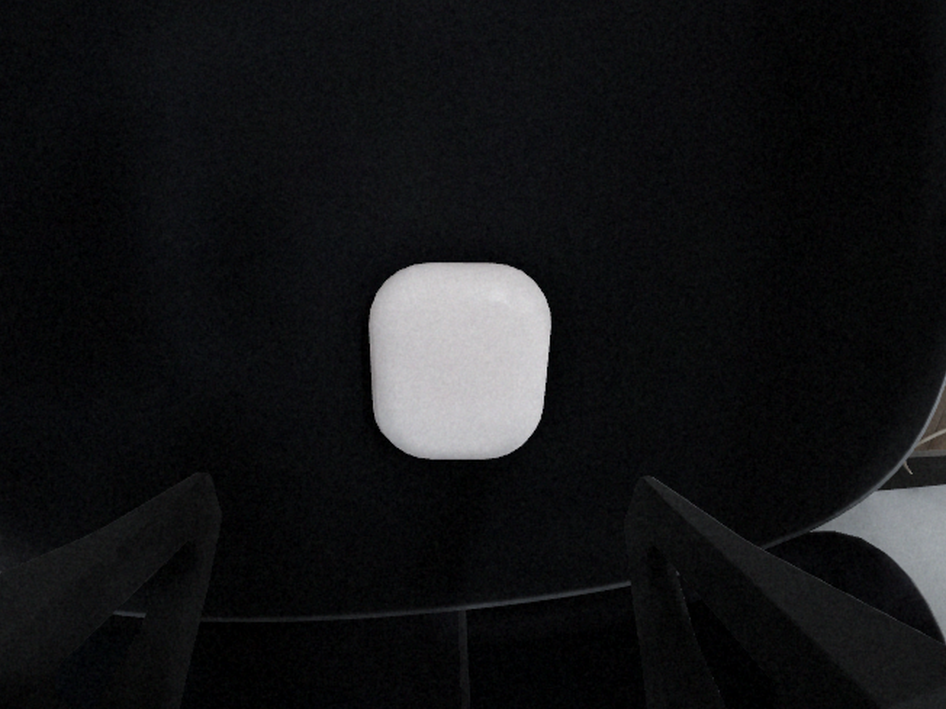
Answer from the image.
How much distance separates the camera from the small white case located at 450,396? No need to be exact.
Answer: It's 16 cm away.
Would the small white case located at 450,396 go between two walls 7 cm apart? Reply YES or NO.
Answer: YES
